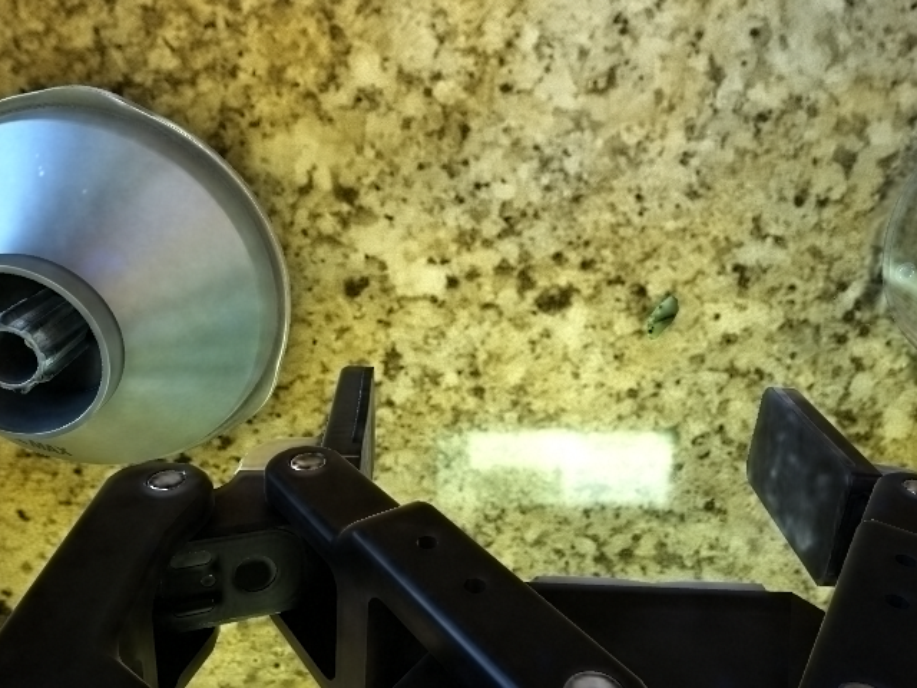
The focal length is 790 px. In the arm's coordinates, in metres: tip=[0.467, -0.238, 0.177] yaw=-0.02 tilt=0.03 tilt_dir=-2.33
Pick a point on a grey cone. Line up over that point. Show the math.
Grey cone: pixel (168, 318)
Spot straight below the gripper: (515, 233)
Error right in the picture: about -0.113 m
Error up in the picture: about -0.020 m
Picture right, in the arm's axes = (cos(yaw), sin(yaw)) = (cos(-0.02), sin(-0.02)) = (1.000, -0.020)
Picture up, in the arm's axes = (-sin(yaw), cos(yaw)) = (0.020, 1.000)
Move = error right * picture right + error up * picture up = -0.113 * (1.000, -0.020) + (-0.020) * (0.020, 1.000) = (-0.113, -0.018) m
New position = tip + move = (0.467, -0.238) + (-0.113, -0.018) = (0.354, -0.256) m
Length of the move = sqrt((-0.113)^2 + (-0.018)^2) = 0.114 m
Lined up to begin with (within 0.02 m)? 0.114 >= 0.02, so no
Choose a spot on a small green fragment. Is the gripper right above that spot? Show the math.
Small green fragment: pixel (654, 326)
Spot straight below the gripper: (515, 233)
Error right in the picture: about 0.059 m
Error up in the picture: about -0.034 m
Picture right, in the arm's axes = (cos(yaw), sin(yaw)) = (cos(-0.02), sin(-0.02)) = (1.000, -0.020)
Picture up, in the arm's axes = (-sin(yaw), cos(yaw)) = (0.020, 1.000)
Move = error right * picture right + error up * picture up = 0.059 * (1.000, -0.020) + (-0.034) * (0.020, 1.000) = (0.058, -0.035) m
New position = tip + move = (0.467, -0.238) + (0.058, -0.035) = (0.525, -0.273) m
Length of the move = sqrt(0.058^2 + (-0.035)^2) = 0.068 m
Lined up (within 0.02 m)? 0.068 >= 0.02, so no
